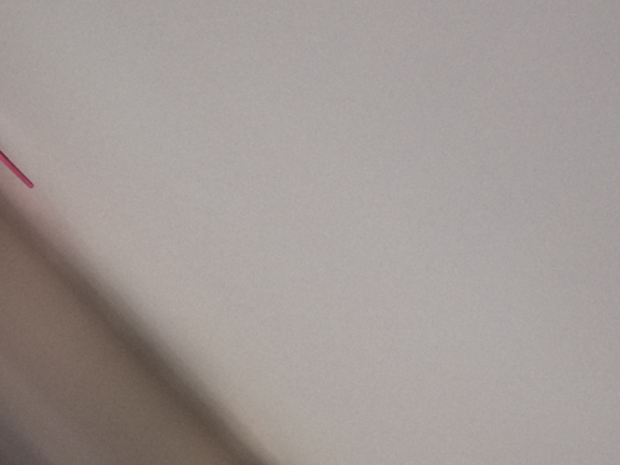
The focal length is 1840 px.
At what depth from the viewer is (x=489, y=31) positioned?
348 millimetres

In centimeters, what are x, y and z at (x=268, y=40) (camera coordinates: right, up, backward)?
(-1.0, 4.5, -43.0)

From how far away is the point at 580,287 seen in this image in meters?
0.397

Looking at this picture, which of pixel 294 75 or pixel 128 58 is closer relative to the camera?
pixel 294 75

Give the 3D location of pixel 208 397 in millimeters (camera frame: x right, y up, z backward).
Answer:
(-40, -65, -723)

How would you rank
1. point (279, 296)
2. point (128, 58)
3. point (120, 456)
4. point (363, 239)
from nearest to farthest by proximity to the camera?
1. point (363, 239)
2. point (128, 58)
3. point (279, 296)
4. point (120, 456)

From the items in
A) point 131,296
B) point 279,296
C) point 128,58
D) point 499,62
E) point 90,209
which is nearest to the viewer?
point 499,62

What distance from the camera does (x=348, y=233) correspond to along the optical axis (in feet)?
1.572

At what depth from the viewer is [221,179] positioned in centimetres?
52.5

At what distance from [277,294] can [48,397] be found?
0.460 metres

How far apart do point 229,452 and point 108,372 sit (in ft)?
0.316

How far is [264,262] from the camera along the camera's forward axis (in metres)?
0.549

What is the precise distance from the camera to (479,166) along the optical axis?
1.287 ft

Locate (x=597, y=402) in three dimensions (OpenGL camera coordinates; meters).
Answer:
(0.068, -0.040, -0.434)

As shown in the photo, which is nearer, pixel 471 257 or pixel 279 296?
pixel 471 257

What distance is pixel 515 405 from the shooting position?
476 mm

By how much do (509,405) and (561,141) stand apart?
0.450 feet

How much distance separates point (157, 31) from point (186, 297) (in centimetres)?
17.9

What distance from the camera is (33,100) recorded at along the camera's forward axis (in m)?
0.613

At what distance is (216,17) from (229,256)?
141 millimetres

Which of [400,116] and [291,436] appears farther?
[291,436]

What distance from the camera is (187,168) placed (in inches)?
21.31

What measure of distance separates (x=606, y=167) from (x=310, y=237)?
0.163m
